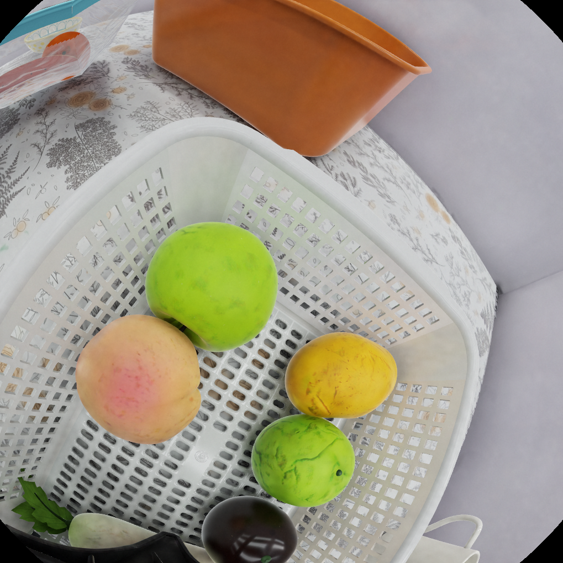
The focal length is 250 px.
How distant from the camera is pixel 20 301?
6.5 centimetres

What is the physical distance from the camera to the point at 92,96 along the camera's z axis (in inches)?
8.10

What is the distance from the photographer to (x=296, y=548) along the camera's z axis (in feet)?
0.40

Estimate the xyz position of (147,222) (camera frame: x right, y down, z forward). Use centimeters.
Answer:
(-7.6, -3.3, 12.8)

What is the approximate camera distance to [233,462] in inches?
6.17

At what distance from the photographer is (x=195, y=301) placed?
0.369 feet

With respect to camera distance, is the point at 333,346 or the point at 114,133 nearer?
the point at 333,346

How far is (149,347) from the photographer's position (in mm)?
103

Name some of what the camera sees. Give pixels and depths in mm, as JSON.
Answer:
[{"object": "white radish", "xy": [132, 527], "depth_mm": 92}, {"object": "green wrinkled fruit", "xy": [279, 455], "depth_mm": 123}, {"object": "pink orange peach", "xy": [157, 402], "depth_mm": 94}, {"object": "white plastic basket", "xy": [206, 186], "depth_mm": 149}, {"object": "green apple", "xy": [208, 299], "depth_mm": 113}, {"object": "dark purple fruit", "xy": [247, 540], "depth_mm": 91}]

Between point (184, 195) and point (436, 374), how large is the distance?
0.22m

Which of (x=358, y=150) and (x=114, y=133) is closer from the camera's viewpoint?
(x=114, y=133)

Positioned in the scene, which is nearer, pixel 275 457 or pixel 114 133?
pixel 275 457

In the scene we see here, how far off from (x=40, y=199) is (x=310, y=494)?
12.71 inches

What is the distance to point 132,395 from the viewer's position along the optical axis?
0.09 m

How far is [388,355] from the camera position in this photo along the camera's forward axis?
172 mm

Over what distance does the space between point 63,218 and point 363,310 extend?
0.618 feet

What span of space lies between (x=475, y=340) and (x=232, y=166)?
0.21 metres

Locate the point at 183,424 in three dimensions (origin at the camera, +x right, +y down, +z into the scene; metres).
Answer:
(-0.049, 0.072, 0.108)
